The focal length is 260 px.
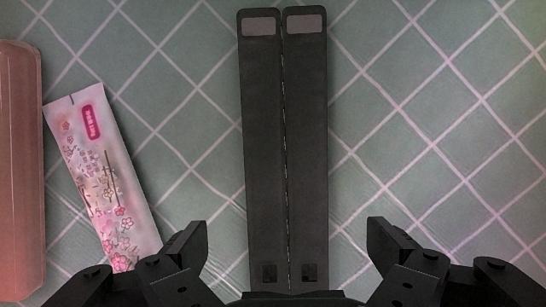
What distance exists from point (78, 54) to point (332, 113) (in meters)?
0.192

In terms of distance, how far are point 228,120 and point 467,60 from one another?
0.590 feet

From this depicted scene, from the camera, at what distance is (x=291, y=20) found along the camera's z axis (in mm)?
174

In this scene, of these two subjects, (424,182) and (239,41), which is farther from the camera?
(424,182)

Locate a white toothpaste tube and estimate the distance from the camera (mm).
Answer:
[127,223], 188 mm

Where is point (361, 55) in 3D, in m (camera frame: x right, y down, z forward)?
(0.064, -0.072, 0.192)

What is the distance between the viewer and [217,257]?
0.692 feet

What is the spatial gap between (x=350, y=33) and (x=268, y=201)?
0.442 ft

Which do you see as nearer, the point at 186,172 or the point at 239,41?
the point at 239,41

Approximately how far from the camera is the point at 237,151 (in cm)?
20.3

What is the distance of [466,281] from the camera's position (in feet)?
0.289

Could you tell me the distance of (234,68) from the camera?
0.195 metres

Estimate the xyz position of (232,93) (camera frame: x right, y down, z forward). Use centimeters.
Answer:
(-3.0, -4.5, 19.8)

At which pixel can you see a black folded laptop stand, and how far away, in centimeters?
(263, 89), 18.1 centimeters

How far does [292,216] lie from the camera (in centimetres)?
19.3

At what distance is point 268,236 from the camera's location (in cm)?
19.5

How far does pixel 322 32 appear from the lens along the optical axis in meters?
0.176

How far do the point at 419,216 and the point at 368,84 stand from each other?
0.362 feet

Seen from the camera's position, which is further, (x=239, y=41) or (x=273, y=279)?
(x=273, y=279)
